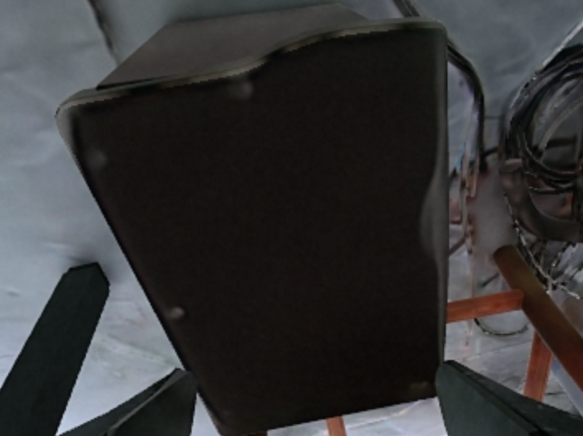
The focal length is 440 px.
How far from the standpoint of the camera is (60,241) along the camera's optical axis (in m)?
0.556

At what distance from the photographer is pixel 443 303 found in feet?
1.059

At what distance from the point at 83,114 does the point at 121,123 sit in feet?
0.060

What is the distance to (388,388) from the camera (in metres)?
0.367

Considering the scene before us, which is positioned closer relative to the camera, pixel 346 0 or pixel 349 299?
pixel 349 299

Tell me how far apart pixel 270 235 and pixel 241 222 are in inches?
0.79

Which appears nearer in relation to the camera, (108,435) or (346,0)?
(108,435)

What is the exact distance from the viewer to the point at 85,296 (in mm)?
517

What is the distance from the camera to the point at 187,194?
0.262 meters

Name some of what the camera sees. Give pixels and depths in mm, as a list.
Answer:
- dark brown low stool [278,199]: 269 mm

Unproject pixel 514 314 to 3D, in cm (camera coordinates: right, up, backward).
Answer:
(36.9, -16.1, -69.1)

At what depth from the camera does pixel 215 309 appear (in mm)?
306

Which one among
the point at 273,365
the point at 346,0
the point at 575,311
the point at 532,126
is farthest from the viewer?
the point at 575,311

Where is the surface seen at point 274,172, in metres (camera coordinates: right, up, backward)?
(-0.009, 0.025, -0.260)

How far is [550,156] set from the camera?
55.6cm

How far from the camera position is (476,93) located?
0.501m

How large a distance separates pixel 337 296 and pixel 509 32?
14.41 inches

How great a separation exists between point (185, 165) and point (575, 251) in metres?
0.614
